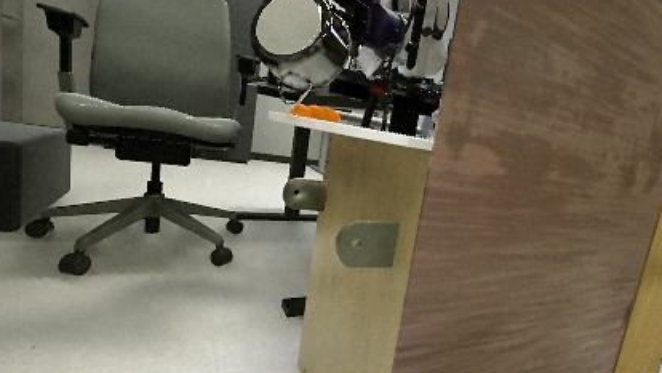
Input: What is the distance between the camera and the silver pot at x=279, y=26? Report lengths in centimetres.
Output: 51.9
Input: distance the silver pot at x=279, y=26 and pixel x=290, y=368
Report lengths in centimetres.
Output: 72.5
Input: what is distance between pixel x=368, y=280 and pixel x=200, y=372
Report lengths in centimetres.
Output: 50.2
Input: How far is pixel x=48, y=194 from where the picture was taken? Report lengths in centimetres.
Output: 186.7
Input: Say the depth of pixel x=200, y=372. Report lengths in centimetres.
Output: 86.0
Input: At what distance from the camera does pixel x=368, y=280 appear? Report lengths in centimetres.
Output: 56.9
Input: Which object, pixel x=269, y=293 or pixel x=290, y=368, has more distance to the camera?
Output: pixel x=269, y=293
